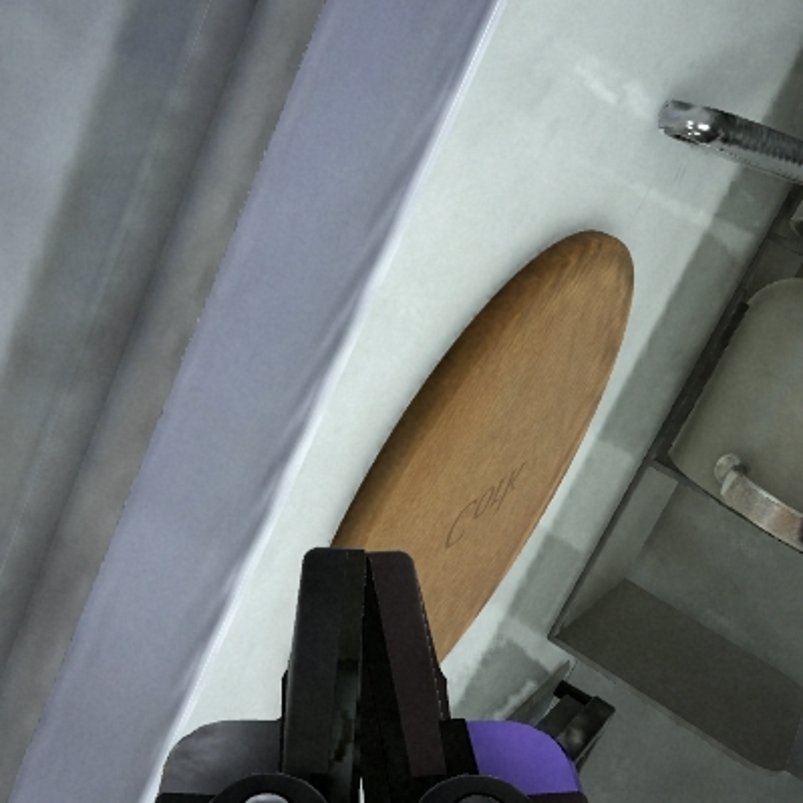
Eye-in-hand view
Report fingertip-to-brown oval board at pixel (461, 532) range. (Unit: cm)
about 22 centimetres
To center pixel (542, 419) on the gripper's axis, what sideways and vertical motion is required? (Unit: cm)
6 centimetres to the right, 10 centimetres down
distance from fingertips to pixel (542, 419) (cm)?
about 24 centimetres
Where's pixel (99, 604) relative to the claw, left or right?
left
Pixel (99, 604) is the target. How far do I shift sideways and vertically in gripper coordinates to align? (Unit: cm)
6 centimetres to the left, 9 centimetres down
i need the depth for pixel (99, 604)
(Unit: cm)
about 28 centimetres
